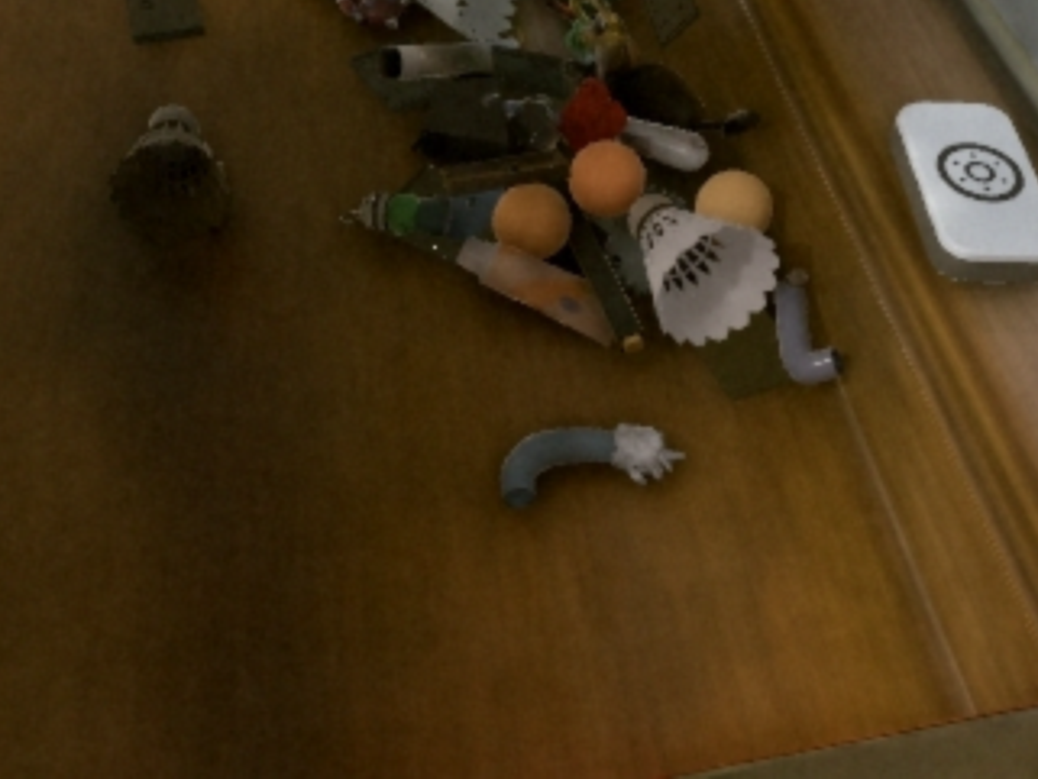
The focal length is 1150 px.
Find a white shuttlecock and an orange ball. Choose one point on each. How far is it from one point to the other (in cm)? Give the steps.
White shuttlecock: at (654, 231), depth: about 54.0 cm
Orange ball: at (538, 234), depth: about 54.9 cm
Offset in the image plane: about 5.5 cm
Depth offset = 54.9 - 54.0 = 0.9 cm
Distance = sqrt(offset in the image plane^2 + depth offset^2) = sqrt(5.5^2 + 0.9^2) = 5.6 cm
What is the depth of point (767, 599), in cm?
46.2
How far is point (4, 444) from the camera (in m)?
0.487
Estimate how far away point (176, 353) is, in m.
0.524
